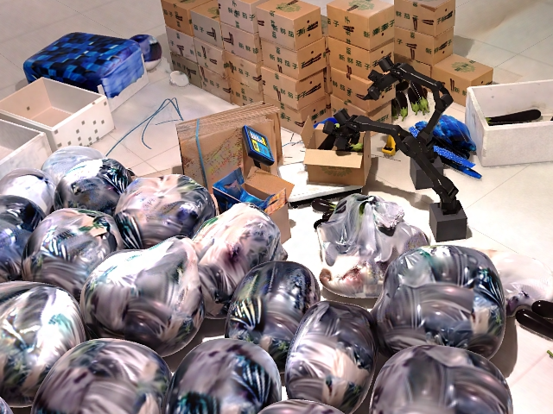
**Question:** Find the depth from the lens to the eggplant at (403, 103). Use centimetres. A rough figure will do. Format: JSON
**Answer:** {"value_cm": 434}

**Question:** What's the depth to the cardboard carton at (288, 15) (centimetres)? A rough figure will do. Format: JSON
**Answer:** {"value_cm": 386}

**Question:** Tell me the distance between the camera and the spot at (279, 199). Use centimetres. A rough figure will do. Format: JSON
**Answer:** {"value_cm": 336}

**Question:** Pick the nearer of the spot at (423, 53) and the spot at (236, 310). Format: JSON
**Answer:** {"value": "spot at (236, 310)"}

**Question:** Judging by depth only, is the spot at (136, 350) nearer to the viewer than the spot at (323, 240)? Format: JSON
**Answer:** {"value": true}

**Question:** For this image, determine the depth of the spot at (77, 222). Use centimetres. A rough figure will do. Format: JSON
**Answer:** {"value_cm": 311}

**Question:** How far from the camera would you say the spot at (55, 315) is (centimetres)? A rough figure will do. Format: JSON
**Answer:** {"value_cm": 279}

